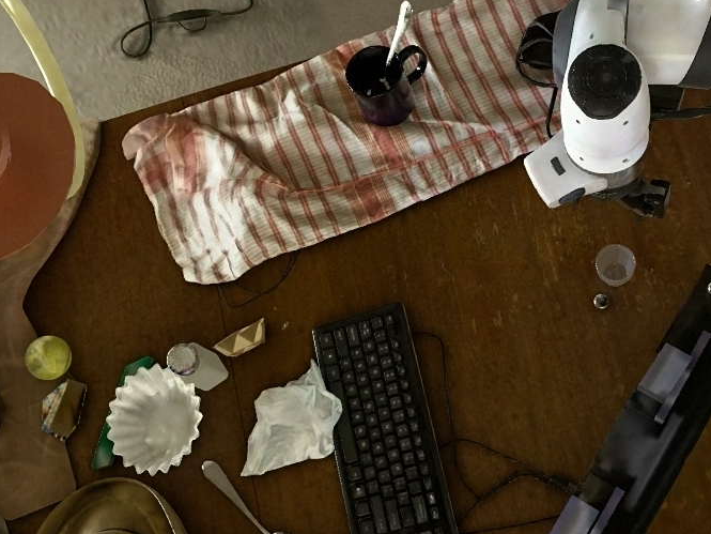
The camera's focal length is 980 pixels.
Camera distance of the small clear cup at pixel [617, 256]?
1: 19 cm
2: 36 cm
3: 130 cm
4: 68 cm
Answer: 3
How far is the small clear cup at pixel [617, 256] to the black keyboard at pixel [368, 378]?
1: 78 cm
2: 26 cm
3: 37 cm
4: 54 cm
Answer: 3
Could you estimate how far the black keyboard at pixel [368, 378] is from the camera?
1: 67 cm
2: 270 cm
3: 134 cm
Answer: 3
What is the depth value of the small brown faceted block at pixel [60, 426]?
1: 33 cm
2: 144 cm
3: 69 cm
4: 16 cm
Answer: 2
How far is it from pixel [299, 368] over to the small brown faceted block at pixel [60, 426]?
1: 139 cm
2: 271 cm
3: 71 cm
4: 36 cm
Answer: 4
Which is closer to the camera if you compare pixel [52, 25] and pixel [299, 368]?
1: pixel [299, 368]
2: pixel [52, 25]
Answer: 1
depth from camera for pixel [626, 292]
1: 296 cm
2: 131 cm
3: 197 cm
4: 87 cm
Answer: 2
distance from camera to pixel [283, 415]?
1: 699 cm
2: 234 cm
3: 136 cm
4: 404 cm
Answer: 3
